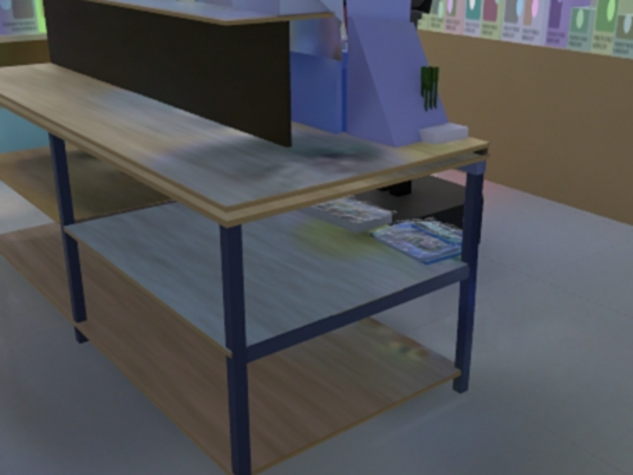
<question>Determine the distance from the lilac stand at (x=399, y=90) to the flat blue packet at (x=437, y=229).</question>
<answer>1.5 feet</answer>
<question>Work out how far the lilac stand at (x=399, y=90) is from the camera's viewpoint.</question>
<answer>6.7 feet</answer>
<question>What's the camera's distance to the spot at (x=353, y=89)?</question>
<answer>6.8 feet</answer>
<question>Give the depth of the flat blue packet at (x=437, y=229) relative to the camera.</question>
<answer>7.5 feet</answer>
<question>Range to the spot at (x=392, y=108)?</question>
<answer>6.6 feet</answer>
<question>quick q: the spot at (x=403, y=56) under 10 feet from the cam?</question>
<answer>yes</answer>
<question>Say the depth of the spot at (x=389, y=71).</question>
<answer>6.6 feet</answer>
